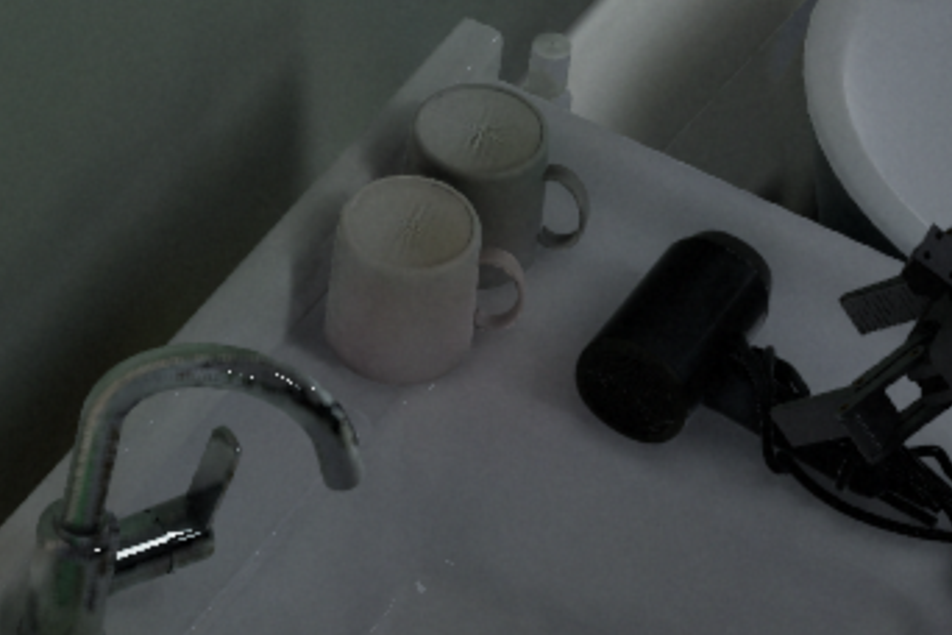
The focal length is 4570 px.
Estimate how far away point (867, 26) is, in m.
3.088
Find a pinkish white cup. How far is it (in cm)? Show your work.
Location: (391, 285)
Edges: (343, 206), (465, 356)
Size in the image = √((465 − 343)² + (356 − 206)²) = 193 px
Physical size ≈ 11.6 cm
Depth = focal length × physical size / size in the image = 4570 × 11.6 / 193 = 274.7 cm
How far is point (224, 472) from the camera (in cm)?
242.2
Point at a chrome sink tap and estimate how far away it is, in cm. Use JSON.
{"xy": [65, 566], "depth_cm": 241.5}
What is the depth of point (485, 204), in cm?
262.9
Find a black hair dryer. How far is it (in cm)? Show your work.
Location: (694, 288)
Edges: (663, 442), (682, 239)
Size in the image = √((682 − 663)² + (442 − 239)²) = 204 px
Physical size ≈ 12.1 cm
Depth = focal length × physical size / size in the image = 4570 × 12.1 / 204 = 271.1 cm
